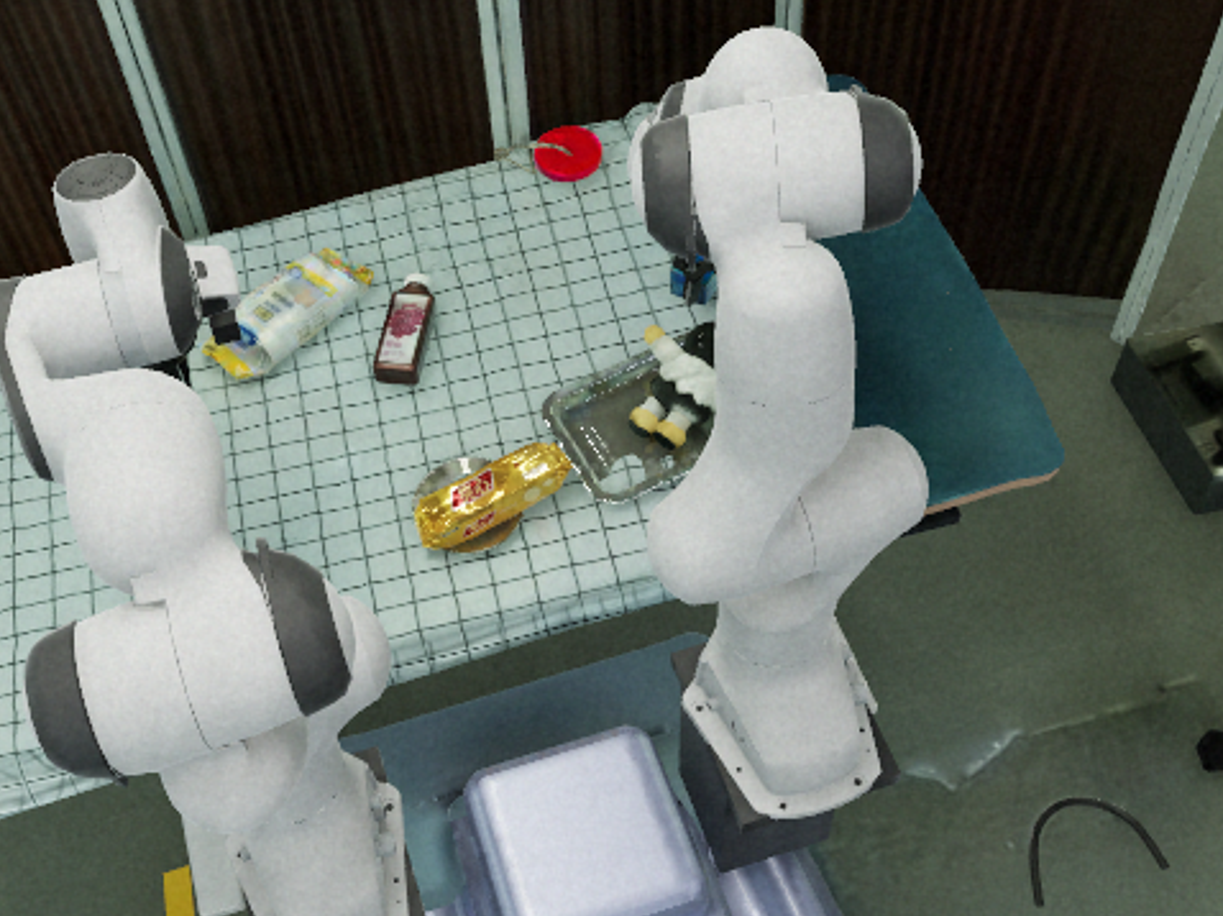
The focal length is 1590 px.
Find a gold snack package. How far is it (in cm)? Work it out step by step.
Pixel: (479, 505)
Endpoints: (417, 532), (567, 457)
Apparent size = sqrt((567 - 417)^2 + (532 - 457)^2) = 168 px
Actual size ≈ 19.3 cm
Distance from the camera = focal length * actual size / apparent size = 1590 * 19.3 / 168 = 182.7 cm
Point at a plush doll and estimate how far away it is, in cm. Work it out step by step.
Pixel: (692, 379)
Endpoints: (672, 340), (672, 450)
Apparent size = 450 - 340 = 110 px
Actual size ≈ 13.5 cm
Distance from the camera = focal length * actual size / apparent size = 1590 * 13.5 / 110 = 195.1 cm
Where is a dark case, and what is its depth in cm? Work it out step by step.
Pixel: (1214, 451)
Endpoints: (1184, 327), (1214, 511)
Apparent size = sqrt((1214 - 1184)^2 + (511 - 327)^2) = 186 px
Actual size ≈ 31.1 cm
Distance from the camera = focal length * actual size / apparent size = 1590 * 31.1 / 186 = 265.9 cm
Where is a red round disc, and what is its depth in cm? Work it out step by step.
Pixel: (574, 144)
Endpoints: (493, 153), (600, 153)
Apparent size = 600 - 493 = 107 px
Actual size ≈ 14.7 cm
Distance from the camera = focal length * actual size / apparent size = 1590 * 14.7 / 107 = 218.4 cm
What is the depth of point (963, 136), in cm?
248.0
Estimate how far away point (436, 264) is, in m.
2.082
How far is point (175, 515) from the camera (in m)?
1.015
